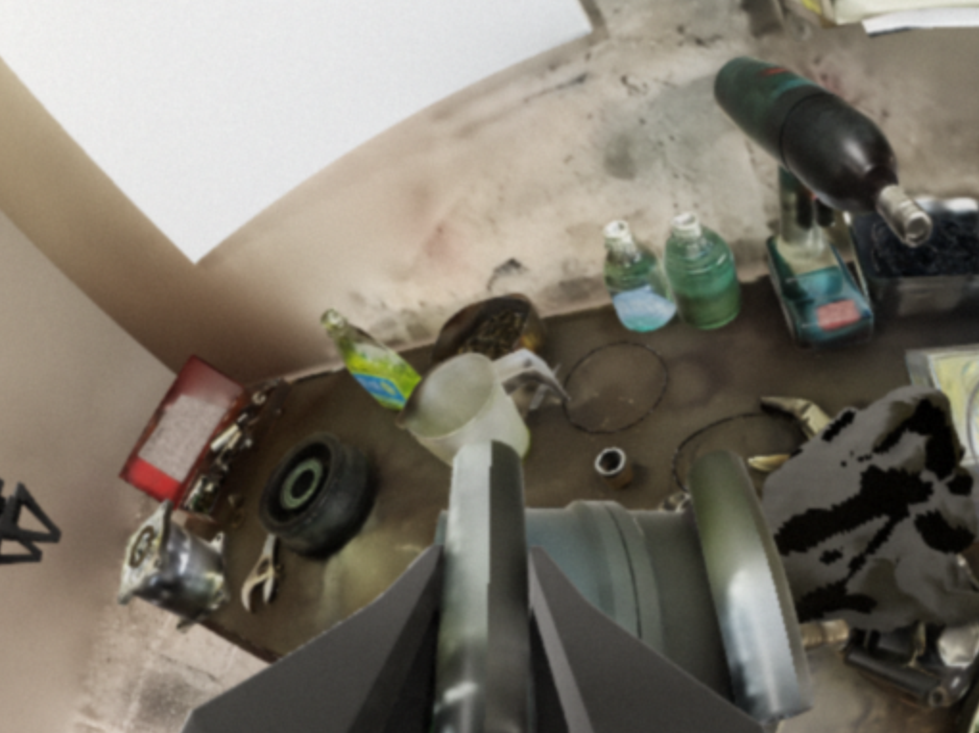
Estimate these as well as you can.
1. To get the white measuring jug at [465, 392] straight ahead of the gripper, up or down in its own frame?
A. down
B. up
A
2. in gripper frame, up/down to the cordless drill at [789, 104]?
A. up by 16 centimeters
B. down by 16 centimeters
A
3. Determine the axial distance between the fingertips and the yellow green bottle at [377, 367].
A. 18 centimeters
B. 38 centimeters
B
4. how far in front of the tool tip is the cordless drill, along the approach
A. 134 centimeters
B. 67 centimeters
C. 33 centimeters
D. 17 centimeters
D
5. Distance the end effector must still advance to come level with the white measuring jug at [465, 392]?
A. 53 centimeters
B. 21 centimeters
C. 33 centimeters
C
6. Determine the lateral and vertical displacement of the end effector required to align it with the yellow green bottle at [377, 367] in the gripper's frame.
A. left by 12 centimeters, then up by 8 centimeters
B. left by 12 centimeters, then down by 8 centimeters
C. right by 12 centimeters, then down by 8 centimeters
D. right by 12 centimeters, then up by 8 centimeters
B
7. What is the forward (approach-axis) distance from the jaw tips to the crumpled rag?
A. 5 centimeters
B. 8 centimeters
B
